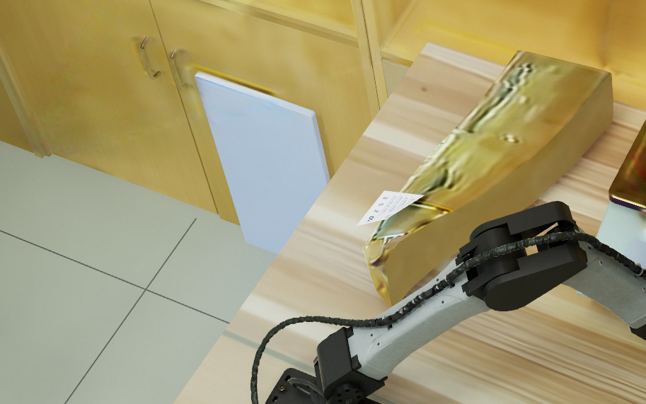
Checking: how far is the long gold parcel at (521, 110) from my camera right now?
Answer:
about 2.22 metres
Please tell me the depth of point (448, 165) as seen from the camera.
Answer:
about 2.18 metres
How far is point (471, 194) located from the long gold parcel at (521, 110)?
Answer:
about 0.17 metres
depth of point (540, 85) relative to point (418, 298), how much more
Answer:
about 0.38 metres
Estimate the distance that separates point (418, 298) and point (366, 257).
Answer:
about 0.26 metres
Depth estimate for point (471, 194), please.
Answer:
about 2.13 metres
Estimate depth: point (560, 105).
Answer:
about 2.21 metres
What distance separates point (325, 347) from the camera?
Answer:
about 1.96 metres
